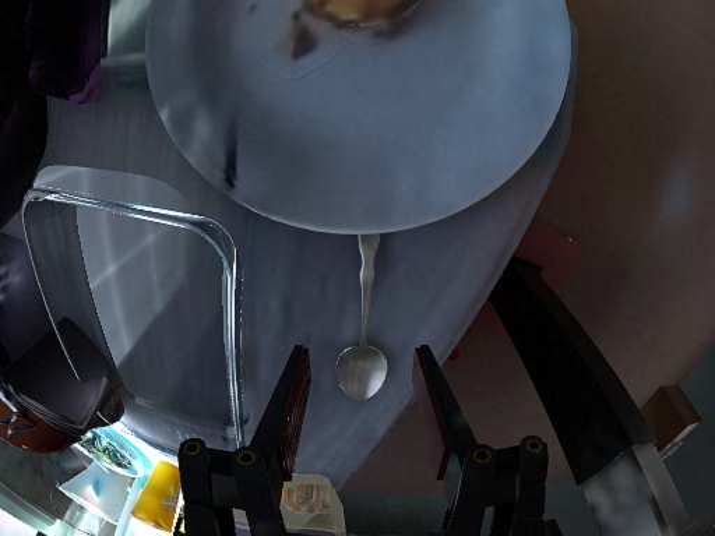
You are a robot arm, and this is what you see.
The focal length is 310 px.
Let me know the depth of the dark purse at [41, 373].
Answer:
176 millimetres.
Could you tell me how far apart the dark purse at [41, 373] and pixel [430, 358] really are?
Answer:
340 millimetres.
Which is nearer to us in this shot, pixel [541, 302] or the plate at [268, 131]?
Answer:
The plate at [268, 131].
